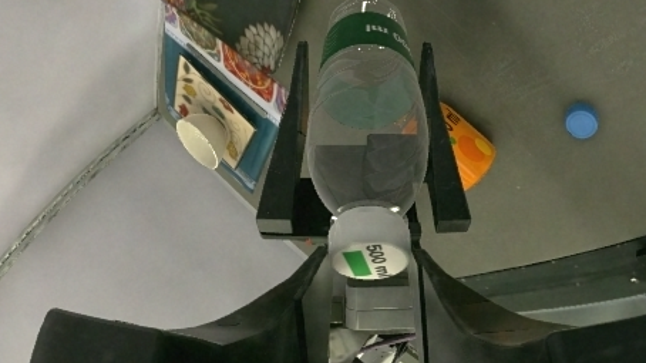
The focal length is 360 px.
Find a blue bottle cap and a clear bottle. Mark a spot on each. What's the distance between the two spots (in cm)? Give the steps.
Blue bottle cap: pixel (579, 125), depth ≈ 28.9 cm
Clear bottle: pixel (350, 98), depth ≈ 15.8 cm
Gap in the image plane ≈ 20.6 cm
Depth gap = 28.9 − 15.8 = 13.1 cm
Straight-line distance = √(gap in the image plane² + depth gap²) = √(20.6² + 13.1²) = 24.4 cm
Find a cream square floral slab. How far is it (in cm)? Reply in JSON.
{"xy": [239, 135], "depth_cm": 63.1}
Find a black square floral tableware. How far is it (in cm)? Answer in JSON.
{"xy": [229, 2], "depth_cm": 41.7}
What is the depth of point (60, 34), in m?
0.364
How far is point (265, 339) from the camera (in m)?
0.062
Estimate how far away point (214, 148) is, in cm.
60.1
